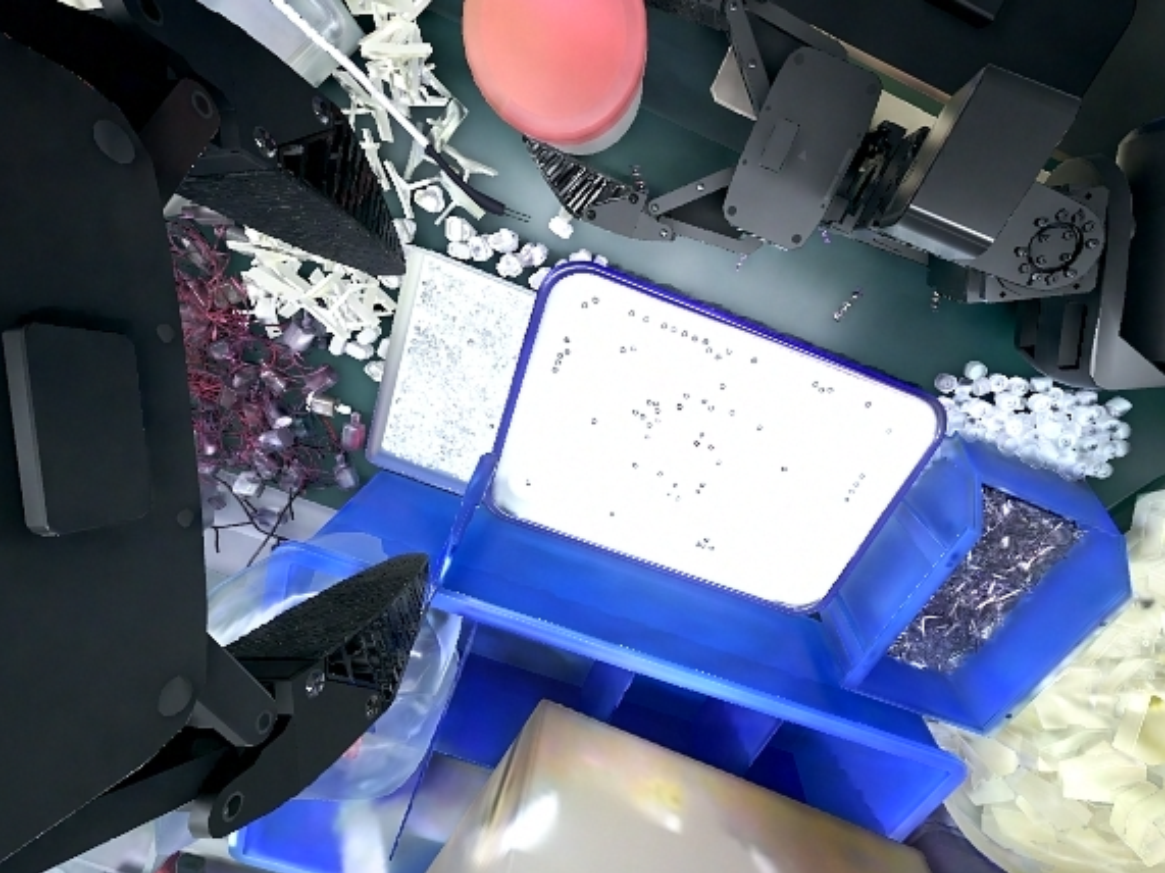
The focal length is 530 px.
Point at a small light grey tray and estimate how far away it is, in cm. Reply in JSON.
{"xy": [384, 402], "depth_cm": 39.1}
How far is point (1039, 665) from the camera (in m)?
0.387
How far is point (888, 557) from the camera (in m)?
0.409
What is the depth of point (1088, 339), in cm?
24.6
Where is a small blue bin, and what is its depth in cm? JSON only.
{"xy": [880, 578], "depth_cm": 41.0}
